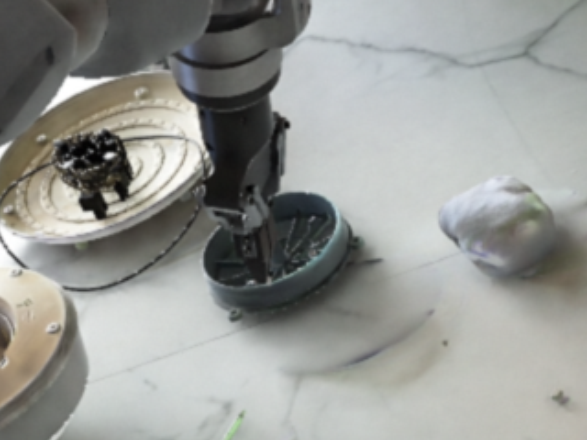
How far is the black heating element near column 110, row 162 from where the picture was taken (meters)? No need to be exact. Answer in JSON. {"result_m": 2.8}
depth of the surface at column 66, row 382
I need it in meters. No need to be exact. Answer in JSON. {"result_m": 2.6}
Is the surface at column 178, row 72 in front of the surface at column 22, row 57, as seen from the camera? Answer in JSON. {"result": false}
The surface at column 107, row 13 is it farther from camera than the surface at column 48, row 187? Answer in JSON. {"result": false}
